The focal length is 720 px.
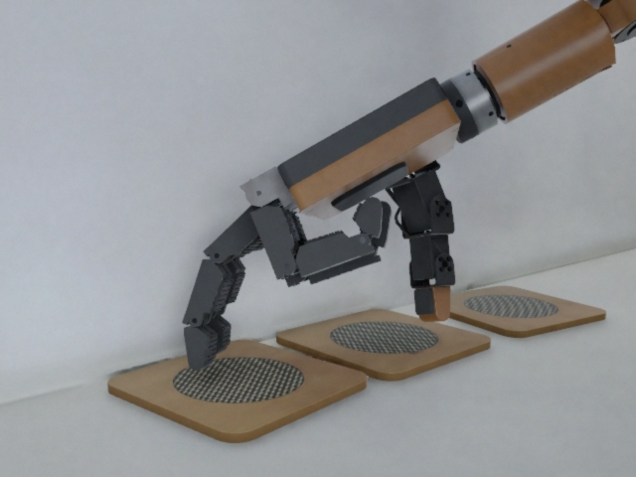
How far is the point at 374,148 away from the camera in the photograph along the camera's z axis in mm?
458

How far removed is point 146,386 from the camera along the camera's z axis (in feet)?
1.76

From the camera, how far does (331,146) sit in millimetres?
462

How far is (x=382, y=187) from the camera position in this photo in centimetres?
53.4

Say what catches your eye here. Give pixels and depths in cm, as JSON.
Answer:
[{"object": "wooden coaster", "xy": [277, 390], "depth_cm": 53.1}]

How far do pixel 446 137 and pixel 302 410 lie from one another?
21.2cm

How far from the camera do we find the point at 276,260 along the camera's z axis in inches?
18.54

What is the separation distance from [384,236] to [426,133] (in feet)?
0.26

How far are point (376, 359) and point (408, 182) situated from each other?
15.0cm

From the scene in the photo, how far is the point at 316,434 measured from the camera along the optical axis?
0.47 meters

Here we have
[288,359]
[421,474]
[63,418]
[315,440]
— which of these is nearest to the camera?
[421,474]

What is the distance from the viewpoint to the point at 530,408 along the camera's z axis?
520mm

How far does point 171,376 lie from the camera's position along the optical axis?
0.56 metres

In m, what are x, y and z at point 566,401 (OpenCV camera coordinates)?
(0.185, 0.121, 0.533)

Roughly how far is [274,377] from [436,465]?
166 mm

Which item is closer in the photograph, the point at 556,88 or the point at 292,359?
the point at 556,88

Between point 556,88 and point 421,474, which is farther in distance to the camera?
point 556,88

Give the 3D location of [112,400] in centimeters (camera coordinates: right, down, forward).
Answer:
(-15.1, 11.9, 52.7)
